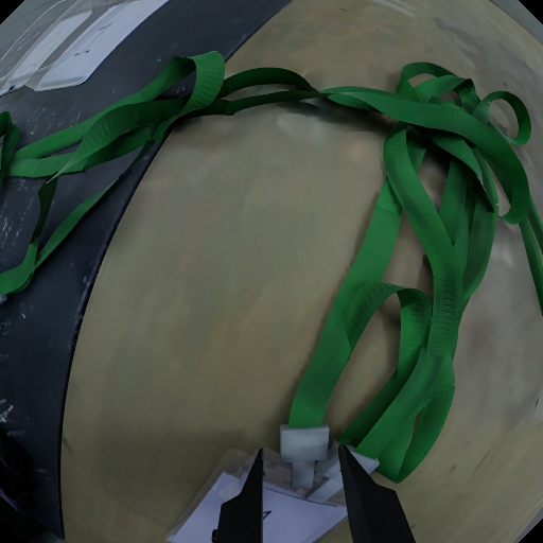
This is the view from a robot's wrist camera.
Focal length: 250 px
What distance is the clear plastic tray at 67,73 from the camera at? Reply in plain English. The distance between the lens and the clear plastic tray at 67,73 is 0.104 m.
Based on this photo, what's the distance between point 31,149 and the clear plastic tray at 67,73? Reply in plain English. The distance from point 31,149 to the clear plastic tray at 67,73 is 0.065 m.
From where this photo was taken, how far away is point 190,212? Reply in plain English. The distance from the camera to point 190,212 comes out to 0.112 m.
